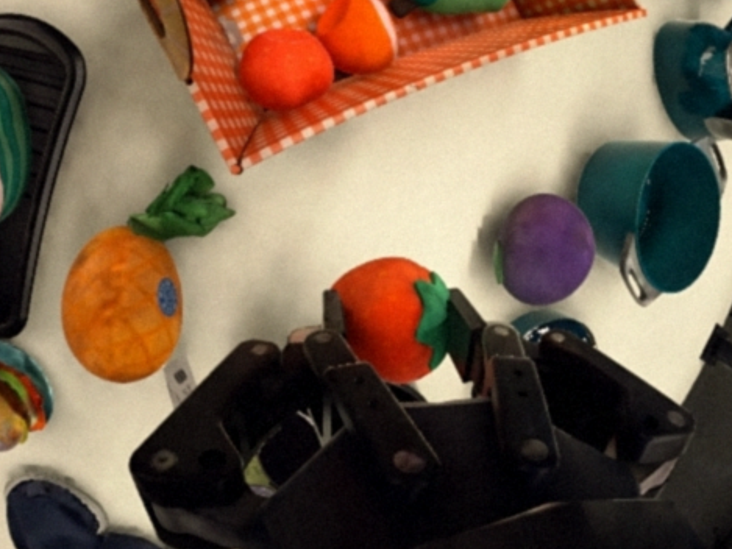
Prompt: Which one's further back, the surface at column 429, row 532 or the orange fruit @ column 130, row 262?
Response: The orange fruit @ column 130, row 262.

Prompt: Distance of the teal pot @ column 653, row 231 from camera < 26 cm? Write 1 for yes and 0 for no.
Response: 0

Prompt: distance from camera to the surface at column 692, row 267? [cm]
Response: 28.5 cm.

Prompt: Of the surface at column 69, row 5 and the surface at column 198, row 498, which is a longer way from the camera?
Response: The surface at column 69, row 5.

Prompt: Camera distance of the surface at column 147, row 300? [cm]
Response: 21.6 cm.

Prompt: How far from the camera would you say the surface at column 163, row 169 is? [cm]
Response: 26.3 cm.

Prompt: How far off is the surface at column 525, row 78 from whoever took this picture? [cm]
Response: 29.2 cm.

